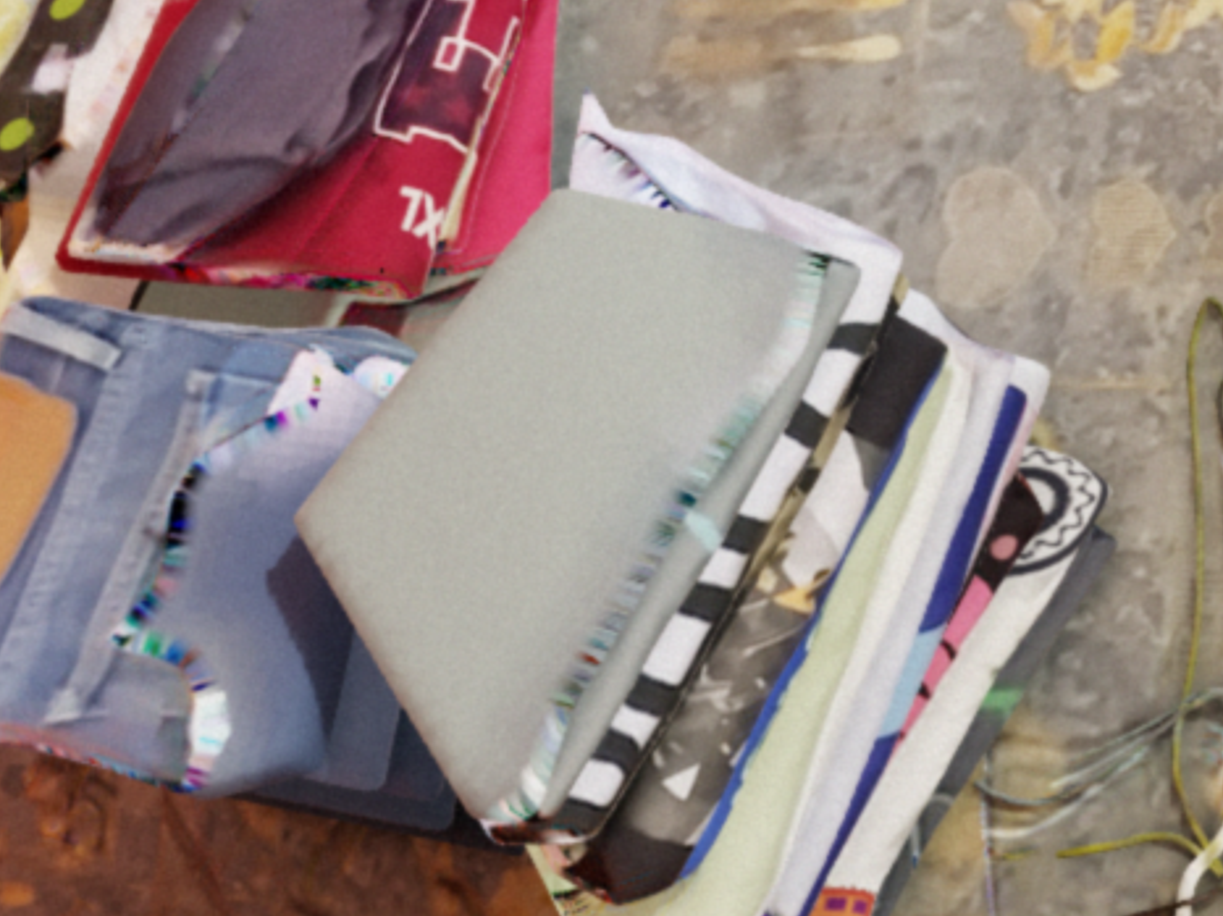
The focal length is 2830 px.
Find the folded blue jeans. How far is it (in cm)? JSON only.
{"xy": [59, 573], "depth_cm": 120.6}
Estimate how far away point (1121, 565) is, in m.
1.25
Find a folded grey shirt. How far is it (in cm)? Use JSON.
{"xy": [615, 444], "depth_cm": 107.5}
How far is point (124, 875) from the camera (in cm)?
145.8
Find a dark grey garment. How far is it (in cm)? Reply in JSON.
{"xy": [229, 69], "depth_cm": 139.3}
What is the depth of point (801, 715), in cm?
115.2
